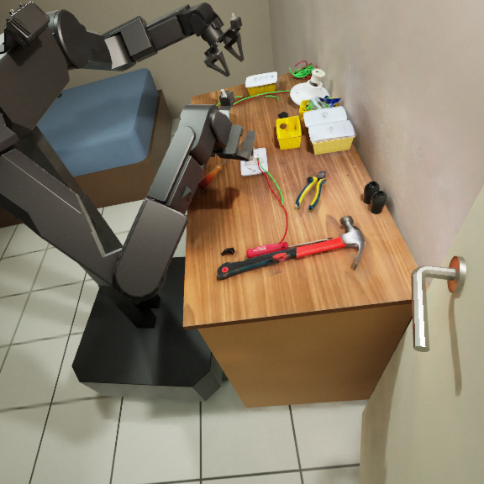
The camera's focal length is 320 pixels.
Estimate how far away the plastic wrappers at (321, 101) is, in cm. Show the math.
Physical size ≈ 10.7 cm
Opposite edges: (308, 103), (340, 99)
Size in the image = √((340 − 308)² + (103 − 99)²) = 32 px
Distance = focal length × physical size / size in the image = 320 × 10.7 / 32 = 107.0 cm
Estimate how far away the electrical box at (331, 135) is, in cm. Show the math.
Physical size ≈ 8.7 cm
Opposite edges: (330, 122), (334, 151)
Size in the image = √((334 − 330)² + (151 − 122)²) = 29 px
Distance = focal length × physical size / size in the image = 320 × 8.7 / 29 = 96.0 cm
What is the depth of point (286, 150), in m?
1.018
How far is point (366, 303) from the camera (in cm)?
65.3
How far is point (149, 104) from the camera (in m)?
2.424
